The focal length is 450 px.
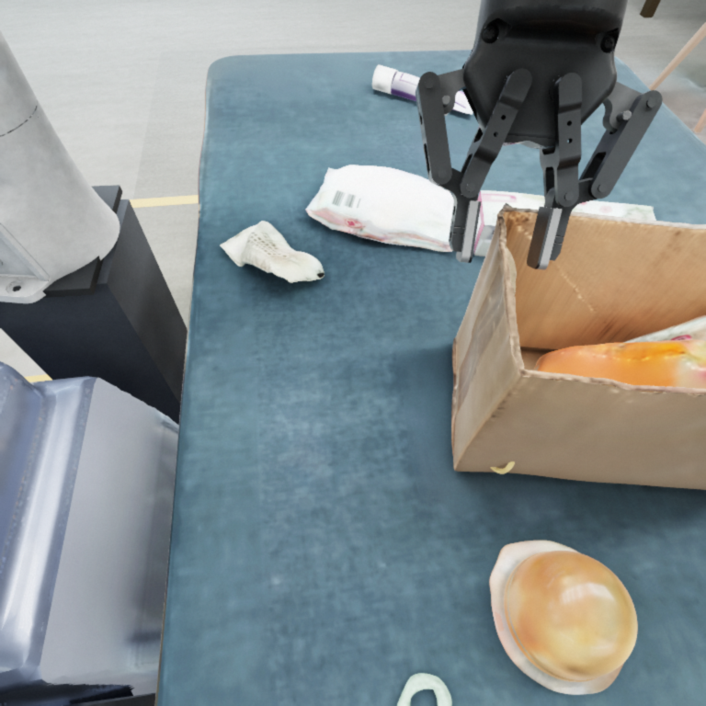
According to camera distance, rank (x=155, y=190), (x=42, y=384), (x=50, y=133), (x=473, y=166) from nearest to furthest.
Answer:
(x=473, y=166) < (x=50, y=133) < (x=42, y=384) < (x=155, y=190)

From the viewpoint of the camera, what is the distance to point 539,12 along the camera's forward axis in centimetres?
22.0

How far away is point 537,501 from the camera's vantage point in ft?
1.166

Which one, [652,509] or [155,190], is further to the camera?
[155,190]

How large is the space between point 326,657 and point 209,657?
76 millimetres

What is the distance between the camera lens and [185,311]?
1405 mm

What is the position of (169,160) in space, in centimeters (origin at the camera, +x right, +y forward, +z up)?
(-75.1, 184.8, 78.8)

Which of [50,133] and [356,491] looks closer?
[356,491]

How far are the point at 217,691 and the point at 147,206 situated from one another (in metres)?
1.729

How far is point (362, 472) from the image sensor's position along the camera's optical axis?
365 mm

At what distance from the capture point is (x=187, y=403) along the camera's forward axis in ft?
1.296

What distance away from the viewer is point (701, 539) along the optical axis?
0.343 m

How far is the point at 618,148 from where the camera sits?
0.257 meters

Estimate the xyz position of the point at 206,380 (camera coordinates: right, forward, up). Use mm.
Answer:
(-133, 409, -25)

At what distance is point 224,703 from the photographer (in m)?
0.279

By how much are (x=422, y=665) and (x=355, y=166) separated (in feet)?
1.644

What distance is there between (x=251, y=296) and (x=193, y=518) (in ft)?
0.733
